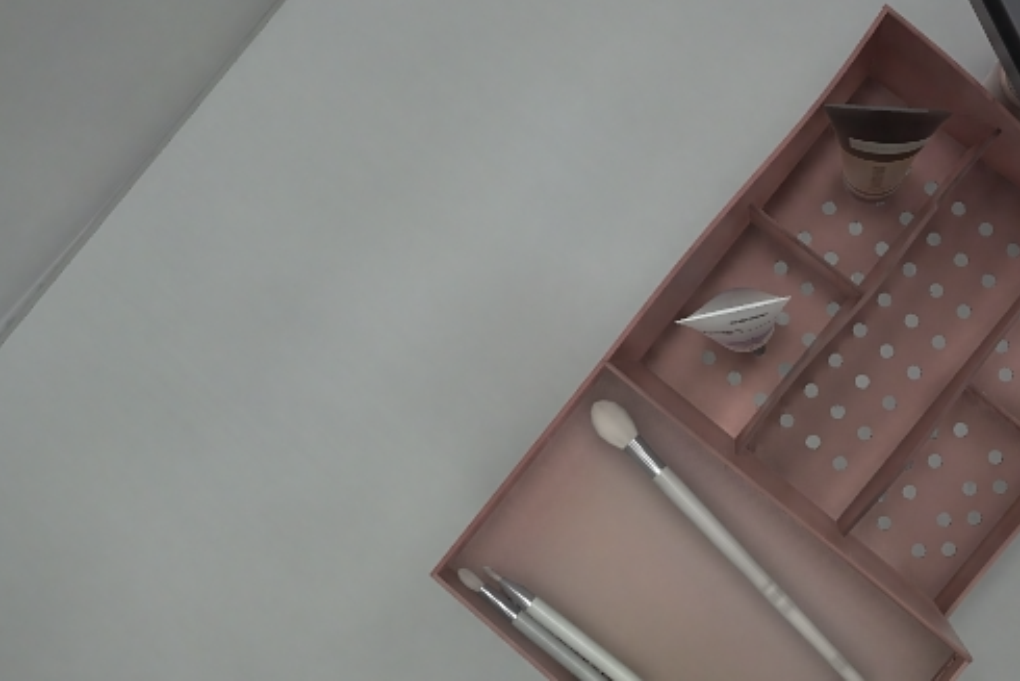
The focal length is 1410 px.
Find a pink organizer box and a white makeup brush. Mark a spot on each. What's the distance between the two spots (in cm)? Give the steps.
Pink organizer box: pixel (771, 502), depth ~ 50.3 cm
White makeup brush: pixel (619, 427), depth ~ 50.5 cm
Gap across the image ~ 6.0 cm
Depth gap = 50.5 - 50.3 = 0.2 cm
Straight-line distance = sqrt(gap across the image**2 + depth gap**2) = sqrt(6.0**2 + 0.2**2) = 6.0 cm
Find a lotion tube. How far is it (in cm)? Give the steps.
Location: (742, 328)
Edge pixels: (717, 341), (745, 287)
Size in pixels = sqrt((745 - 717)**2 + (341 - 287)**2) = 61 px
True size ~ 2.2 cm
Distance = focal length * true size / size in pixels = 1410 * 2.2 / 61 = 50.9 cm
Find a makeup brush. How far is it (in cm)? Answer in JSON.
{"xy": [531, 629], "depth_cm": 50.6}
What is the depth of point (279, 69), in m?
0.641
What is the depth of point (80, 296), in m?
0.648
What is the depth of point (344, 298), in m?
0.629
